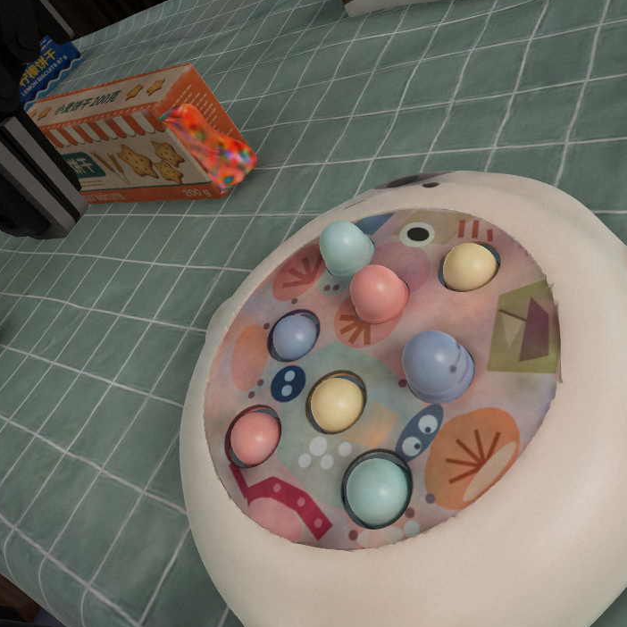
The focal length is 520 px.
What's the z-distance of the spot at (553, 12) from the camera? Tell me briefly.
326 mm.
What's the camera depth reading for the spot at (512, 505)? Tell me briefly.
Roughly 143 mm.
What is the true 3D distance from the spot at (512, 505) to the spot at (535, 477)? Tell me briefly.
roughly 10 mm
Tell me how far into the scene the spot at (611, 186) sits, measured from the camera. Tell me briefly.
About 240 mm from the camera.
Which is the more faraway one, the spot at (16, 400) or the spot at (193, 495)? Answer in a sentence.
The spot at (16, 400) lies farther out.
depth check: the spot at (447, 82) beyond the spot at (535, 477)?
Yep.
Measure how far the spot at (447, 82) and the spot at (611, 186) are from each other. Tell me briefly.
Estimated: 148 mm.
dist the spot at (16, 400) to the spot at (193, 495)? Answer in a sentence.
The distance is about 240 mm.
